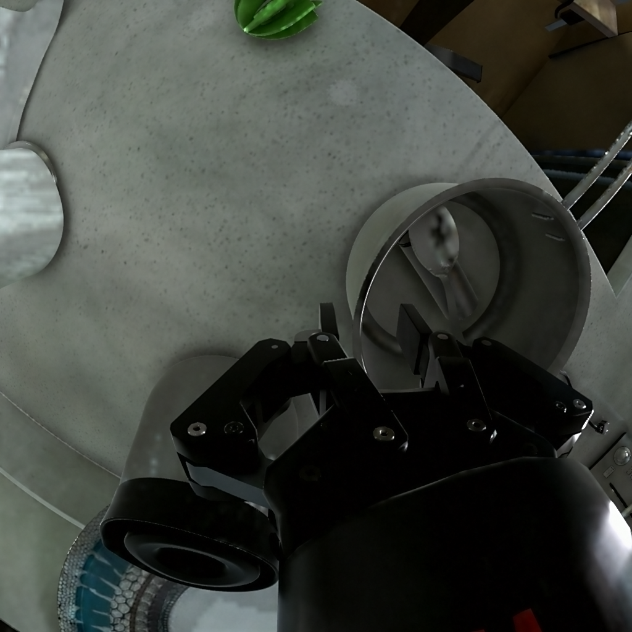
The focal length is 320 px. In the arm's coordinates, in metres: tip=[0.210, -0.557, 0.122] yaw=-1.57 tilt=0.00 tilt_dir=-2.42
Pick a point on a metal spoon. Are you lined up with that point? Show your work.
Metal spoon: at (428, 234)
Going straight down, the gripper lands at: (351, 286)
Offset right in the image: about 0.044 m
Offset up in the image: about 0.042 m
Image right, in the arm's axes = (cos(yaw), sin(yaw)) = (cos(-1.57), sin(-1.57)) = (0.001, -1.000)
Image up, in the arm's axes = (-sin(yaw), cos(yaw)) = (1.000, 0.001)
Move = offset right * image right + offset up * image up = 0.044 * (0.001, -1.000) + 0.042 * (1.000, 0.001) = (0.042, -0.044) m
New position = tip + move = (0.210, -0.557) + (0.042, -0.044) = (0.252, -0.601) m
Distance to move = sqrt(0.042^2 + (-0.044)^2) = 0.061 m
Lined up (within 0.02 m)? 0.061 >= 0.02, so no
